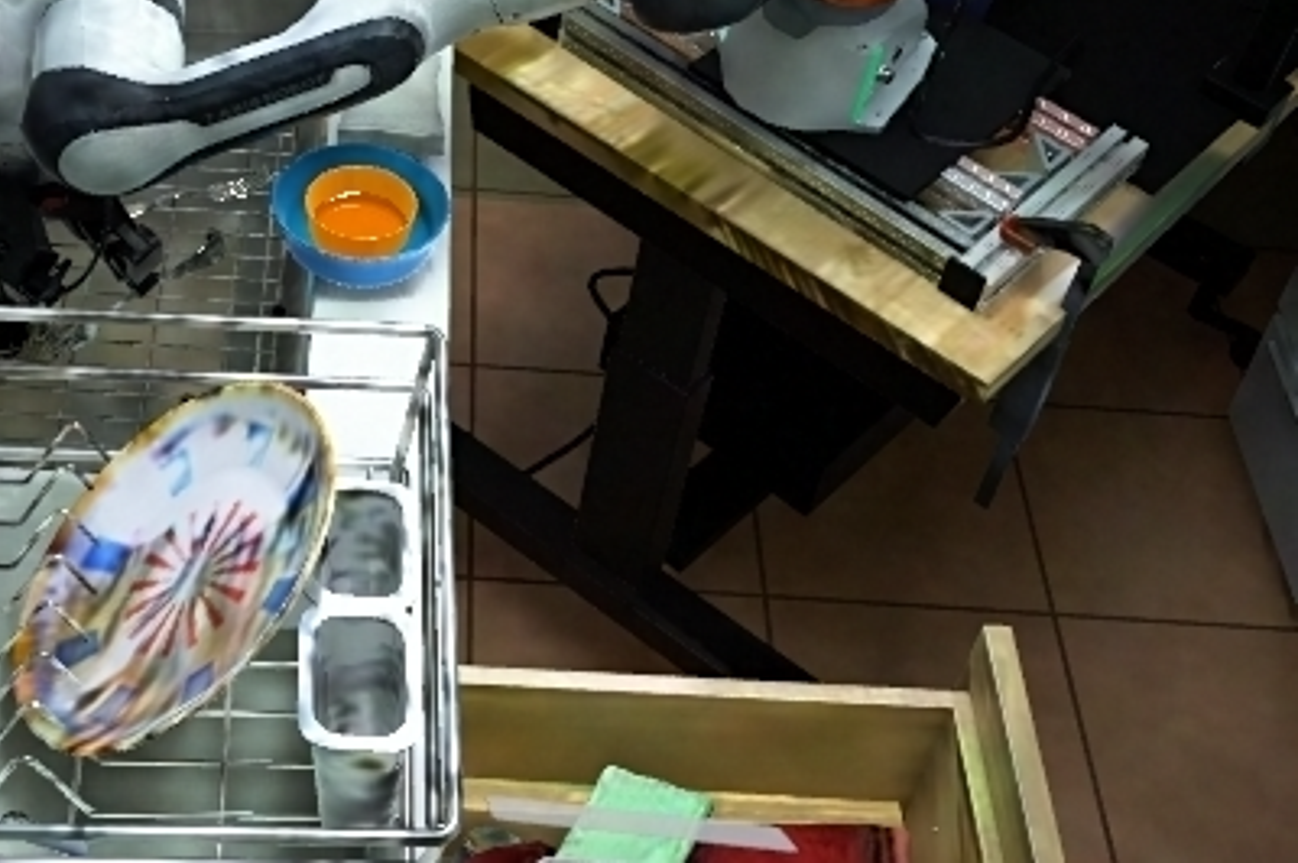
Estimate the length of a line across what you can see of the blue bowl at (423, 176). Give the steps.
Real size ≈ 11.4 cm
Opposite edges: (276, 214), (446, 214)
Size in pixels = 446 - 276 = 170 px
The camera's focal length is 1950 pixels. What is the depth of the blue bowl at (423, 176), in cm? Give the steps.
Depth = focal length * real size / size in pixels = 1950 * 11.4 / 170 = 130.8 cm
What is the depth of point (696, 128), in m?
1.773
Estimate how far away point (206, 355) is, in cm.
157.7
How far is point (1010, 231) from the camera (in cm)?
164.3
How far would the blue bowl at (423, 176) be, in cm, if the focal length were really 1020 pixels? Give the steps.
Depth = focal length * real size / size in pixels = 1020 * 11.4 / 170 = 68.4 cm
